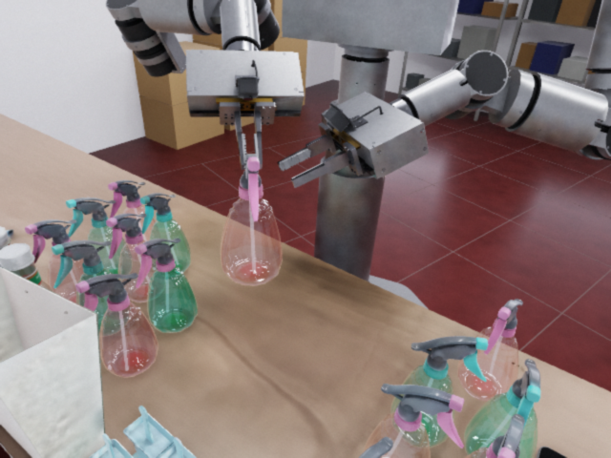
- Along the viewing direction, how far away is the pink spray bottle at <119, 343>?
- 66.3 centimeters.
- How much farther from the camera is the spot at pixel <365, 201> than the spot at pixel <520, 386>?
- 47.7 centimeters.
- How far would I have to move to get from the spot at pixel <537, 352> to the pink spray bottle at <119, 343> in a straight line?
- 172.0 centimeters.
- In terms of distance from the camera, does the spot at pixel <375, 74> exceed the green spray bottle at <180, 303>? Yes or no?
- Yes.
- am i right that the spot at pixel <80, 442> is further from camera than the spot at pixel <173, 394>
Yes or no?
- No.
